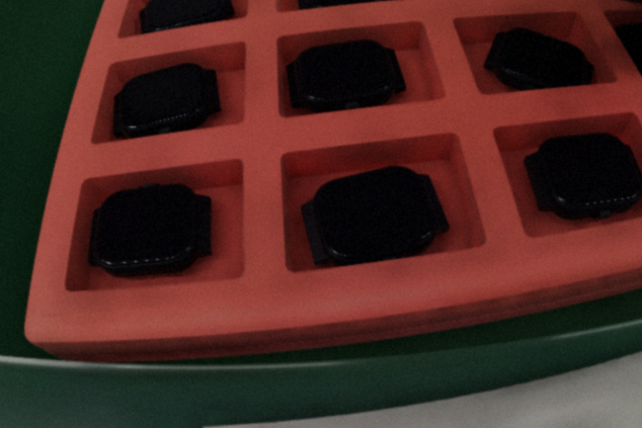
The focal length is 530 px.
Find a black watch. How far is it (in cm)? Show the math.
Location: (368, 203)
Opposite edges: (306, 234), (439, 202)
Size in the image = √((439 − 306)² + (234 − 202)²) = 137 px
True size ≈ 6.1 cm
Distance from the camera = focal length × true size / size in the image = 530 × 6.1 / 137 = 23.6 cm
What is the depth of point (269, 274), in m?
0.206
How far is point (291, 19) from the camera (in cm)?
29.1
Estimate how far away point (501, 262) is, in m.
0.204
